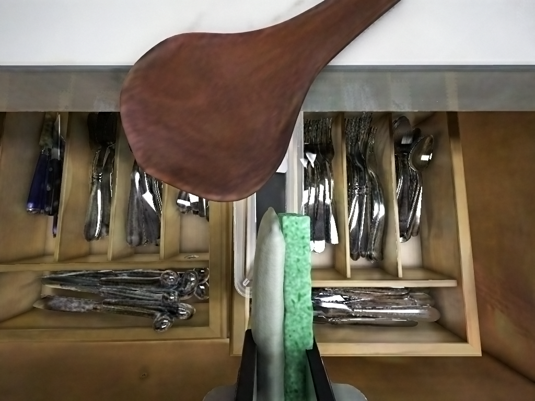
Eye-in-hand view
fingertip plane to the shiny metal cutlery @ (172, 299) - 102 mm
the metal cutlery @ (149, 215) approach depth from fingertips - 141 mm
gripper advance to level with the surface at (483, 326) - 137 mm
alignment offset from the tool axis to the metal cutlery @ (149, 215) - left by 169 mm / up by 57 mm
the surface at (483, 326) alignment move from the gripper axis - right by 290 mm / down by 94 mm
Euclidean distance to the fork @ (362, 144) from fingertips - 250 mm
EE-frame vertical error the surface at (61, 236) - up by 31 mm
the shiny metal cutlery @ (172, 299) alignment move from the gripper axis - left by 117 mm / down by 36 mm
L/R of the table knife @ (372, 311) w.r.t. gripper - right
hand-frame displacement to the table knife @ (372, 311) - right by 134 mm / down by 70 mm / forward by 130 mm
